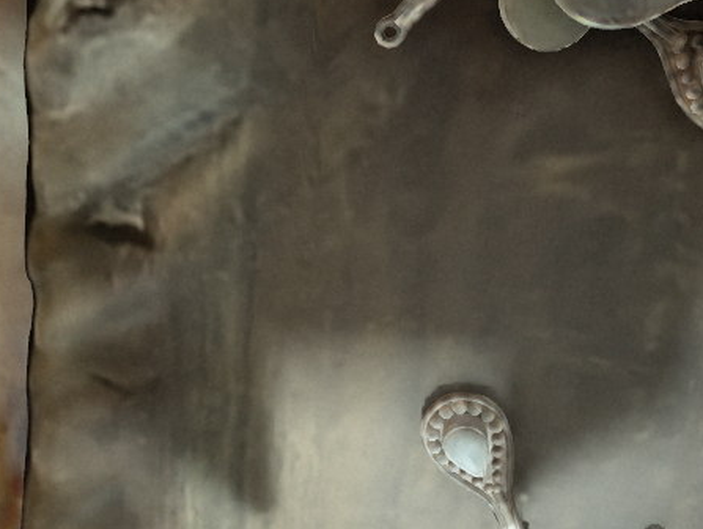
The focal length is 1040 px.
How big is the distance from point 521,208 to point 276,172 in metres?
0.027

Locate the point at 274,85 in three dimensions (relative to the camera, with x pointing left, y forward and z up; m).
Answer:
(0.008, 0.111, 0.019)

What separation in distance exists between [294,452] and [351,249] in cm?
2.7

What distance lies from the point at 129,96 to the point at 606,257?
5.5 cm

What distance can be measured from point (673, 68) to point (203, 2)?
1.92 inches

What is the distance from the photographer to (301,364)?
0.404 feet

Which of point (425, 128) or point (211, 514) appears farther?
point (211, 514)

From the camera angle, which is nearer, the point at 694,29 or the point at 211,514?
the point at 694,29

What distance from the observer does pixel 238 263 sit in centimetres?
11.9

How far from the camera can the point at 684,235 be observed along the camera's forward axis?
0.374 feet

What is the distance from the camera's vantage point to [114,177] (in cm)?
12.1

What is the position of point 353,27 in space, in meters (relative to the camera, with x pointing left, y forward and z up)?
(0.000, 0.108, 0.025)

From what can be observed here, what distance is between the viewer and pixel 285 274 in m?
0.119

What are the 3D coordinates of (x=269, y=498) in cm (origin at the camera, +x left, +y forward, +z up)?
(1.0, 13.0, -2.9)

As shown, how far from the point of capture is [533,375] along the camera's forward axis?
12.1cm

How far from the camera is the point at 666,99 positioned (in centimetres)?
10.9

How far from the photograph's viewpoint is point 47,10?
11.7 cm

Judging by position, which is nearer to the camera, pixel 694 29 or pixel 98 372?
pixel 694 29

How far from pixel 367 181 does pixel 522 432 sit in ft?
0.118

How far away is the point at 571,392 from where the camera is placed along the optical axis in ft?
0.400

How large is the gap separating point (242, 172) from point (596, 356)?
4.6 centimetres
